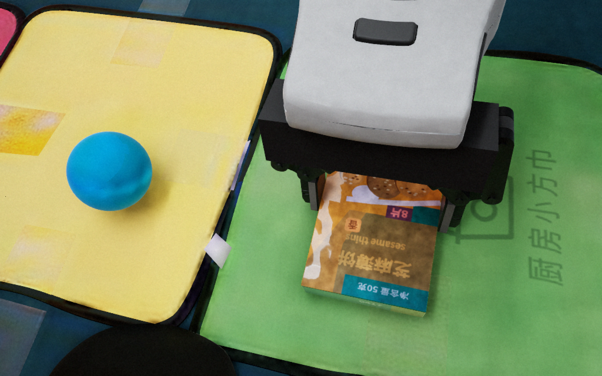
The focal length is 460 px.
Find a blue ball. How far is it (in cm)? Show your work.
Position in the image: (109, 158)
Endpoints: (109, 131), (109, 210)
Apparent span = 210 − 131 = 79 px
Actual span ≈ 6.1 cm
Distance from the camera = focal length × actual span ÷ apparent span = 460 × 6.1 ÷ 79 = 35.5 cm
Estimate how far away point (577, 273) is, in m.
0.32
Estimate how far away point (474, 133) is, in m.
0.17
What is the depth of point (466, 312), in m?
0.32
